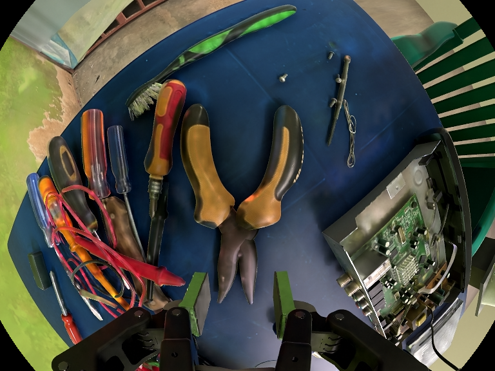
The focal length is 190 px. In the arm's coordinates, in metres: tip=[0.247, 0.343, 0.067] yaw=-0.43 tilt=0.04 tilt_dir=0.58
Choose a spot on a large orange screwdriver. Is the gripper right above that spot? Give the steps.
Large orange screwdriver: pixel (97, 175)
Spot straight below the gripper: (241, 272)
Offset right in the picture ≈ -0.124 m
Offset up in the picture ≈ 0.078 m
Picture right, in the arm's axes = (cos(yaw), sin(yaw)) = (cos(-0.43), sin(-0.43)) = (0.909, -0.417)
Picture up, in the arm's axes = (-sin(yaw), cos(yaw)) = (0.417, 0.909)
Move = offset right · picture right + offset up · picture up = -0.124 · (0.909, -0.417) + 0.078 · (0.417, 0.909) = (-0.080, 0.123) m
Goal = tip + move = (0.247, 0.343) + (-0.080, 0.123) = (0.167, 0.466) m
Distance to move = √((-0.080)² + 0.123²) = 0.147 m
Lined up (within 0.02 m)? 0.147 ≥ 0.02, so no
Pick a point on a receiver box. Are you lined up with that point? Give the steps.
Receiver box: pixel (427, 199)
Spot straight below the gripper: (241, 272)
Offset right in the picture ≈ 0.209 m
Offset up in the picture ≈ 0.054 m
Picture right, in the arm's axes = (cos(yaw), sin(yaw)) = (cos(-0.43), sin(-0.43)) = (0.909, -0.417)
Picture up, in the arm's axes = (-sin(yaw), cos(yaw)) = (0.417, 0.909)
Move = offset right · picture right + offset up · picture up = 0.209 · (0.909, -0.417) + 0.054 · (0.417, 0.909) = (0.212, -0.038) m
Goal = tip + move = (0.247, 0.343) + (0.212, -0.038) = (0.459, 0.305) m
Distance to move = √(0.212² + (-0.038)²) = 0.215 m
Lined up (within 0.02 m)? 0.215 ≥ 0.02, so no
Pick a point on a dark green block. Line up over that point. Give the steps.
Dark green block: pixel (44, 271)
Spot straight below the gripper: (241, 272)
Offset right in the picture ≈ -0.281 m
Offset up in the picture ≈ -0.053 m
Picture right, in the arm's axes = (cos(yaw), sin(yaw)) = (cos(-0.43), sin(-0.43)) = (0.909, -0.417)
Picture up, in the arm's axes = (-sin(yaw), cos(yaw)) = (0.417, 0.909)
Move = offset right · picture right + offset up · picture up = -0.281 · (0.909, -0.417) + (-0.053) · (0.417, 0.909) = (-0.278, 0.069) m
Goal = tip + move = (0.247, 0.343) + (-0.278, 0.069) = (-0.031, 0.412) m
Distance to move = √((-0.278)² + 0.069²) = 0.286 m
Lined up to begin with (within 0.02 m)? 0.286 ≥ 0.02, so no
